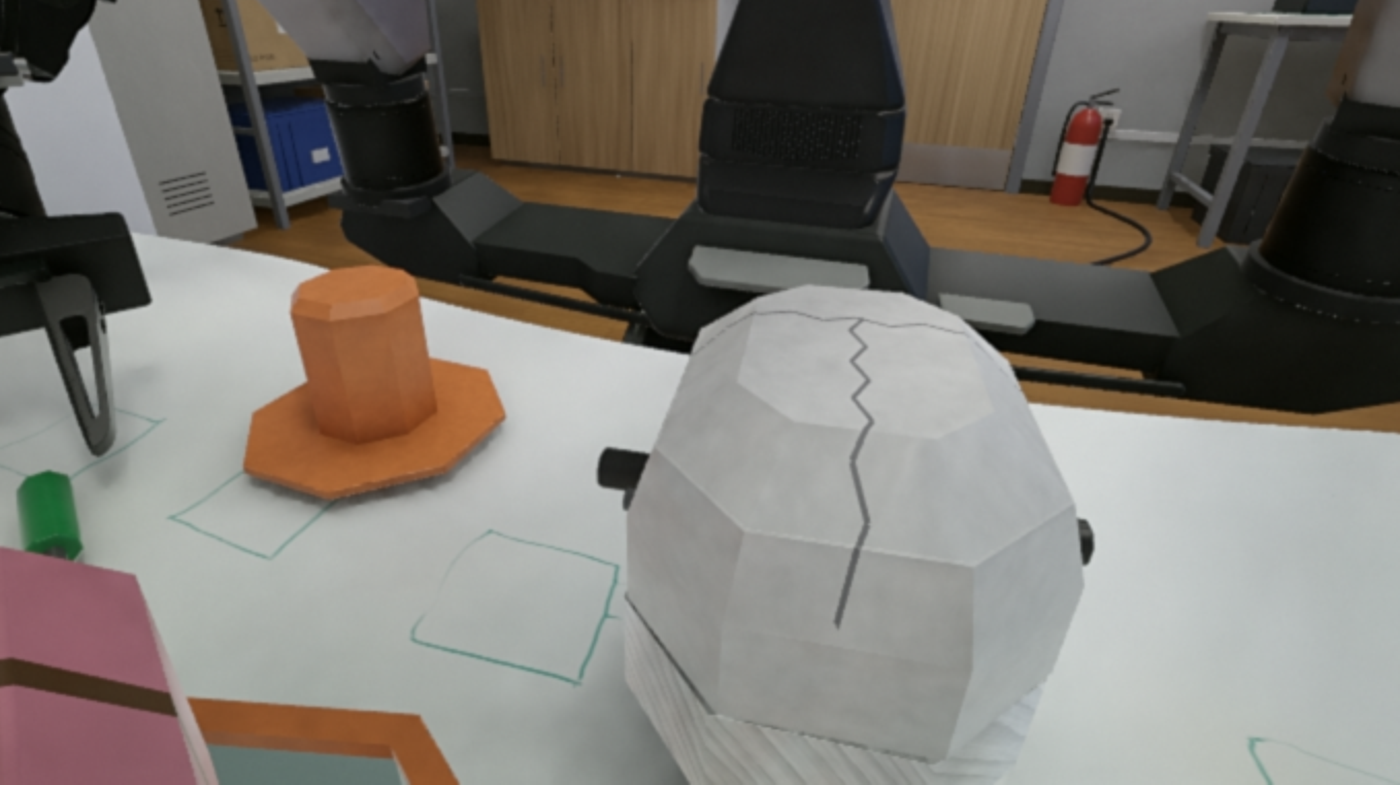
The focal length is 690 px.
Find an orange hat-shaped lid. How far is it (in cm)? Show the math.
Position in the image: (368, 328)
Edges: (352, 494), (418, 296)
Size in pixels = √((418 - 352)² + (494 - 296)²) = 209 px
True size ≈ 8.2 cm
Depth = focal length · true size / size in pixels = 690 · 8.2 / 209 = 27.1 cm
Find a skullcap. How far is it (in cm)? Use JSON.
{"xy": [902, 561], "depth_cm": 10.4}
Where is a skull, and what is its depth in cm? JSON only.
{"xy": [693, 720], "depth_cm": 12.7}
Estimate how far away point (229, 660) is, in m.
0.206
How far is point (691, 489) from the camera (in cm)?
11.9
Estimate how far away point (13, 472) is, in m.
0.283
